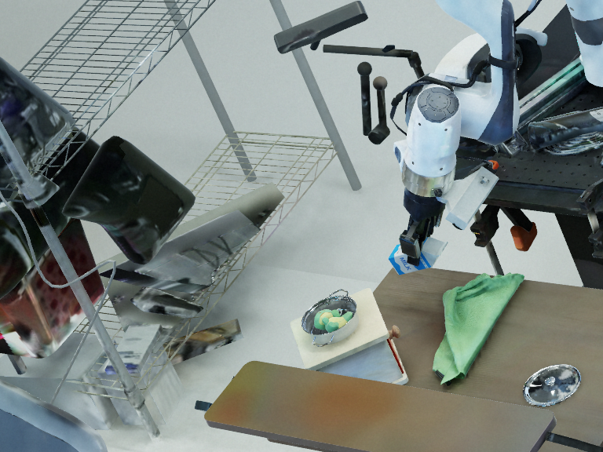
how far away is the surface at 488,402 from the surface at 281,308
1.95m.

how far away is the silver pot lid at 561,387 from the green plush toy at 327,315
0.42m.

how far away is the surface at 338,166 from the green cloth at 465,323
1.98m.

